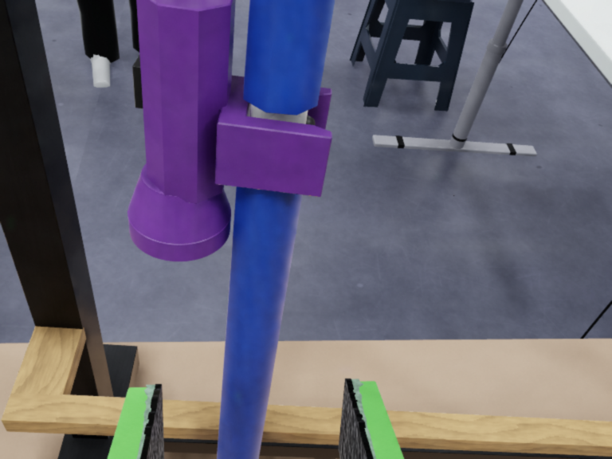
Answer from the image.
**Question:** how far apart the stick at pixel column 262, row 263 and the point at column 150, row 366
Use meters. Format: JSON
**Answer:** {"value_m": 0.276}

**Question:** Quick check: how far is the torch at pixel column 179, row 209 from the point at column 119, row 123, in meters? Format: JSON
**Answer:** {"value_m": 1.987}

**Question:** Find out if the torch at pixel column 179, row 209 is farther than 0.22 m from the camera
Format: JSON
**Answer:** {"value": false}

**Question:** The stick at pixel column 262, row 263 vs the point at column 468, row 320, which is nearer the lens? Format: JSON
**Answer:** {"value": "stick at pixel column 262, row 263"}

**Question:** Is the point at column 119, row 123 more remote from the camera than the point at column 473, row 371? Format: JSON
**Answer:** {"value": true}

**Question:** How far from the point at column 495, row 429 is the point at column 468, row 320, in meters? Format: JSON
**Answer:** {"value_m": 1.427}

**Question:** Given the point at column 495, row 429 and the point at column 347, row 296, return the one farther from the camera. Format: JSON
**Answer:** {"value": "point at column 347, row 296"}

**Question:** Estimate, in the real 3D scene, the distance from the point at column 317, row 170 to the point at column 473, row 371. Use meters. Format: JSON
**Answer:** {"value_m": 0.346}

